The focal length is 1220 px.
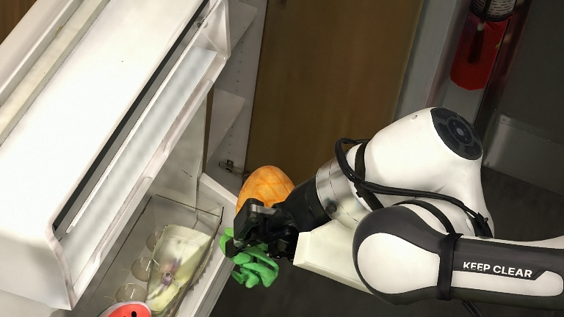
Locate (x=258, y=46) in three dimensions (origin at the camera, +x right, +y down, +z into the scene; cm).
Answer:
(-5.4, -26.3, 286.8)

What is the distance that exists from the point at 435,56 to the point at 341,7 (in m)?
0.283

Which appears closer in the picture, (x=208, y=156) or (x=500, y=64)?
(x=208, y=156)

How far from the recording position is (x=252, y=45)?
287.4 centimetres

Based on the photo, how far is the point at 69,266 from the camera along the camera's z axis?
1280 mm

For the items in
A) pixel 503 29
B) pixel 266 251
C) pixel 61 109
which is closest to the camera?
pixel 61 109

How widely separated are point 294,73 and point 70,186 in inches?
66.77

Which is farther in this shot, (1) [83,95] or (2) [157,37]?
(2) [157,37]

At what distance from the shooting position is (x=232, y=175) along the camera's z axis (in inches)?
126.47

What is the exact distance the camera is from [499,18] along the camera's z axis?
3127mm

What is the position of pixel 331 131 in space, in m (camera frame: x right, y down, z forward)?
(0.120, -0.065, 2.948)

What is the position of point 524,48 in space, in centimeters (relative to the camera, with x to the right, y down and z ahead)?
(65.2, -29.7, 327.6)

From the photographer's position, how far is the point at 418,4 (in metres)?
2.587

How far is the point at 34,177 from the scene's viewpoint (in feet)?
3.958

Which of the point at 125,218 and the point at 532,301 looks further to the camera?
the point at 125,218

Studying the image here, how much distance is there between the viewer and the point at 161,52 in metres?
1.362

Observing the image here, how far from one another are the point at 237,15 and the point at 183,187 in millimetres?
1083

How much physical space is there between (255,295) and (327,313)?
0.643 ft

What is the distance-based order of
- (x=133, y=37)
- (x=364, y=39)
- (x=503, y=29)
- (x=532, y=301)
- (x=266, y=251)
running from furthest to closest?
(x=503, y=29)
(x=364, y=39)
(x=266, y=251)
(x=133, y=37)
(x=532, y=301)

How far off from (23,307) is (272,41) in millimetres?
1642

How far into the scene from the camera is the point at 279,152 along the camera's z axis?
10.094 ft

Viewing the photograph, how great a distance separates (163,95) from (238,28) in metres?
1.282

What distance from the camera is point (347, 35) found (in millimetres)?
2728
